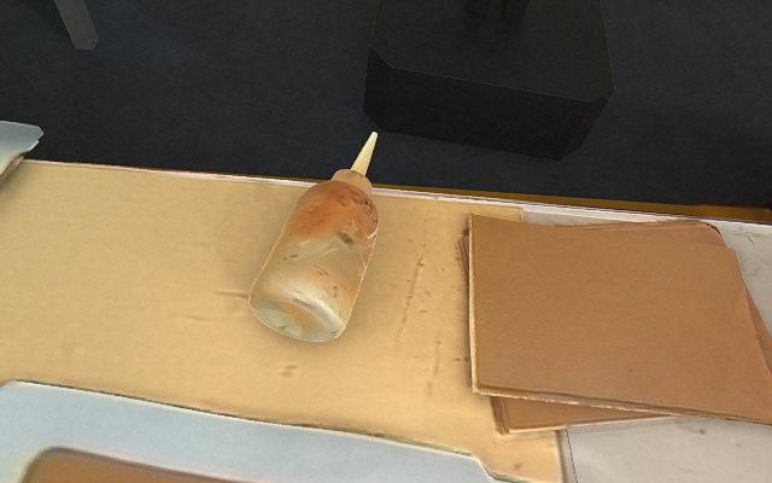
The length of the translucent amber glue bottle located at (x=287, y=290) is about 4 in.
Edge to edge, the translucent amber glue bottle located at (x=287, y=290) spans 2 in.
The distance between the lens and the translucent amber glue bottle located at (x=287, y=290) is 12 in.
